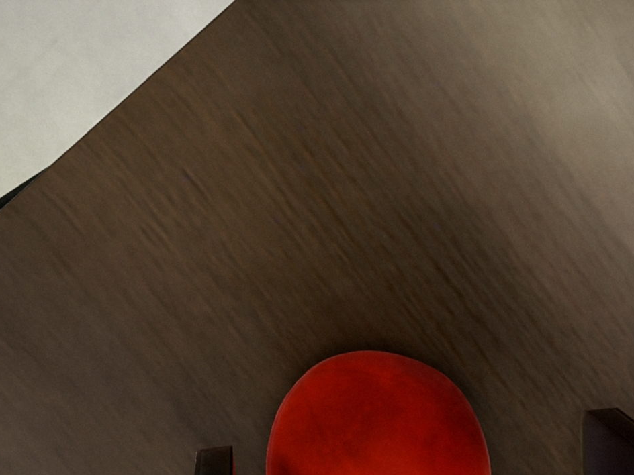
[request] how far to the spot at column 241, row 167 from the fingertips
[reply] 0.076 m.
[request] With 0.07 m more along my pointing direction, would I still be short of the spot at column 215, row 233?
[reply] No.
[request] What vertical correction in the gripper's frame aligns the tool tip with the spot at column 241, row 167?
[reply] Up by 0.061 m.
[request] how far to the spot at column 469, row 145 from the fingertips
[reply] 0.073 m.
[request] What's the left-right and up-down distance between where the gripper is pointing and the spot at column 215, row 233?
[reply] Left by 0.040 m, up by 0.045 m.
